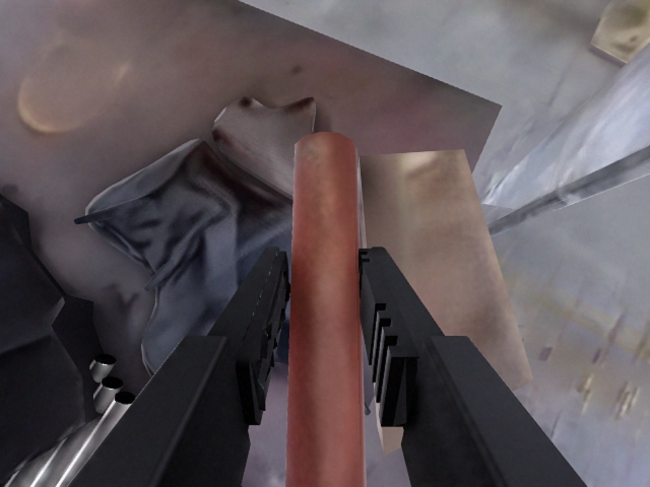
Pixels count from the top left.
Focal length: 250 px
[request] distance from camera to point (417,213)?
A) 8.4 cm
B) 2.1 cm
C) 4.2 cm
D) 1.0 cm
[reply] A
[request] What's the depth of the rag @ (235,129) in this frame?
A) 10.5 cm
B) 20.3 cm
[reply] B
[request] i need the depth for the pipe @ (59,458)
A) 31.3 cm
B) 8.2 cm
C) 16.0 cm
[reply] C
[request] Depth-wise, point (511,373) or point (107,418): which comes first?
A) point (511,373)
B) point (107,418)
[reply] A
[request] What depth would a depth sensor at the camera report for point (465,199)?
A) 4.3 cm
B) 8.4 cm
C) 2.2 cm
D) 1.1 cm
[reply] B
